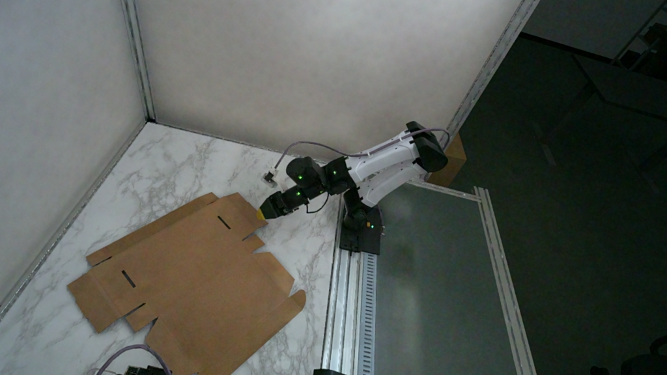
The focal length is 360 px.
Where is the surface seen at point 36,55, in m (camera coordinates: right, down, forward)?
(-0.620, -0.276, 0.745)

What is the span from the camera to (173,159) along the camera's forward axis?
45.97 inches

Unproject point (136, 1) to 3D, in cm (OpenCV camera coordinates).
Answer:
(-55.8, -52.7, 101.2)

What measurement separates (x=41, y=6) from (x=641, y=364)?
2.228 m

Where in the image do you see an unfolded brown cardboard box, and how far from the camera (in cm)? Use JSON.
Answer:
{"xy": [216, 314], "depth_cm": 86.8}

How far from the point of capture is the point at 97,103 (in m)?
0.991

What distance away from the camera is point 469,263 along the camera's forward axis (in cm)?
116.2

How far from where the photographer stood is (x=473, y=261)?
1171 mm

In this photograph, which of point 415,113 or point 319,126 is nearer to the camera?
point 415,113

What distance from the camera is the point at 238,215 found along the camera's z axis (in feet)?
3.469

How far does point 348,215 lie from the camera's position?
1.054 meters

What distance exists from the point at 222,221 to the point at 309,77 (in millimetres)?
524

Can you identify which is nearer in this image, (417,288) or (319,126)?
(417,288)

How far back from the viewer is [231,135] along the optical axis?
1352mm

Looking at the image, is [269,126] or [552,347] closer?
[269,126]

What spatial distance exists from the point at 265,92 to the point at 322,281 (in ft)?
2.120

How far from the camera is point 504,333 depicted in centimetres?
102.5

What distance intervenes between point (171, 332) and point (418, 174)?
72.1 cm
